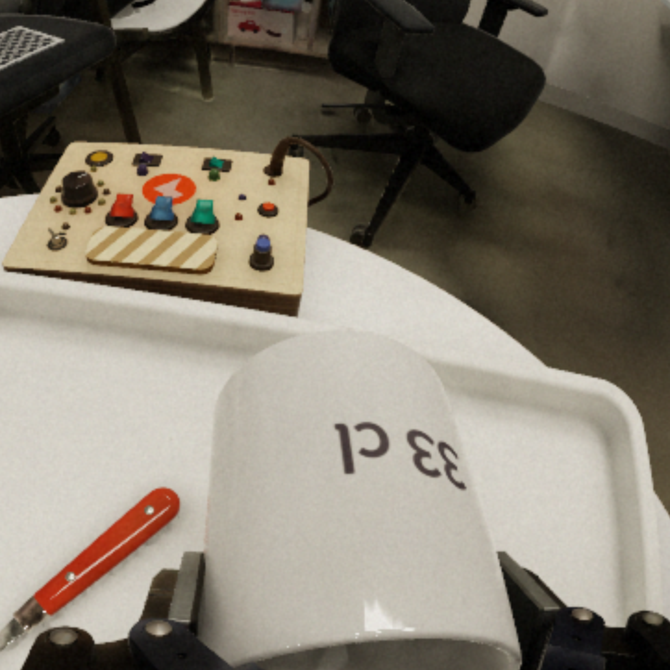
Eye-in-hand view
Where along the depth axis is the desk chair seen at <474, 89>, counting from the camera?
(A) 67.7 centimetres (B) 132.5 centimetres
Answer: B
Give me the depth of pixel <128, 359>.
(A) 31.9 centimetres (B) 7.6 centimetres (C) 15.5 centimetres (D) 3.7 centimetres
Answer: A
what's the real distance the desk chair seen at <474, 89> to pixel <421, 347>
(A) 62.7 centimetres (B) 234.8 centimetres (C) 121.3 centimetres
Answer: C
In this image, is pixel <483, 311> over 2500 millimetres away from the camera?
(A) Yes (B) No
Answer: B
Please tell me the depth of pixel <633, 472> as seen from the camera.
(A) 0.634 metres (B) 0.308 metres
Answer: B
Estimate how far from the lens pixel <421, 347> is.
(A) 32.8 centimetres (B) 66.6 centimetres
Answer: A
